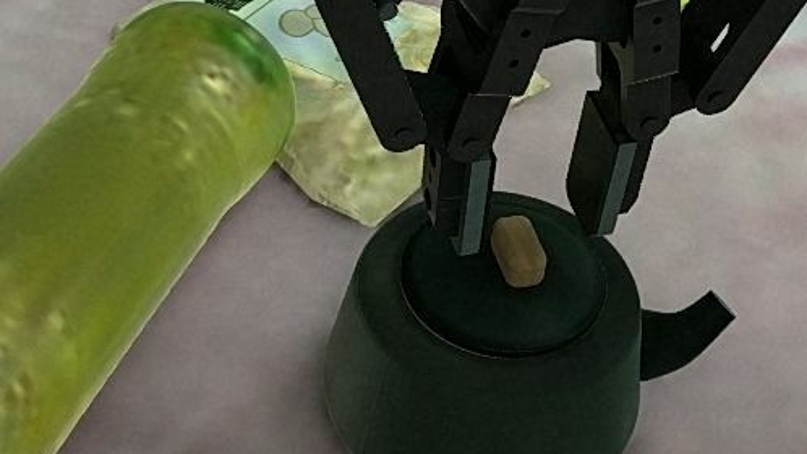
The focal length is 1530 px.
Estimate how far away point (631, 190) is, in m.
0.421
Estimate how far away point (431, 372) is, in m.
0.416
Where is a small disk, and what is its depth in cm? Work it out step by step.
Pixel: (516, 310)
Endpoints: (400, 279), (605, 279)
Size in the image = 605 - 400 = 205 px
Real size ~ 6.0 cm
Depth = focal length * real size / size in the image = 1530 * 6.0 / 205 = 44.8 cm
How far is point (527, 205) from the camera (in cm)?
47.0
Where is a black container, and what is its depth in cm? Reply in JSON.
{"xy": [483, 414], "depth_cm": 41.5}
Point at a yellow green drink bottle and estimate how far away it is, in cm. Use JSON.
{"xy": [169, 167], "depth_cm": 45.7}
